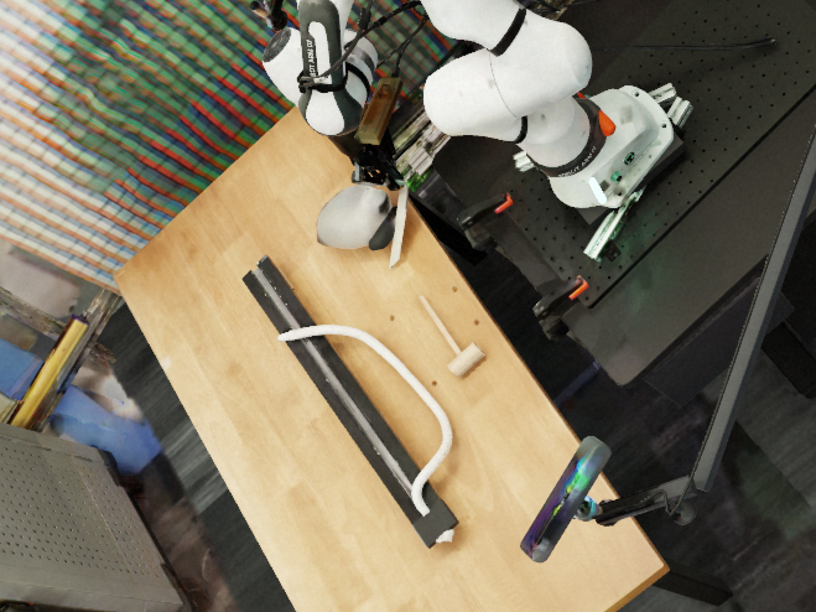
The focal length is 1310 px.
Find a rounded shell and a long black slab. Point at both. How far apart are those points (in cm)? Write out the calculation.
Rounded shell: at (367, 213), depth: about 235.5 cm
Long black slab: at (365, 421), depth: about 232.4 cm
Difference across the image: about 37.3 cm
Depth difference = 235.5 - 232.4 = 3.1 cm
Distance = sqrt(difference across the image^2 + depth difference^2) = sqrt(37.3^2 + 3.1^2) = 37.4 cm
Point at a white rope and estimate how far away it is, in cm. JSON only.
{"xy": [447, 430], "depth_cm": 227.9}
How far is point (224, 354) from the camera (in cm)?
254.2
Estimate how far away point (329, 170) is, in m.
2.536
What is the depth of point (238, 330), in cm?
254.2
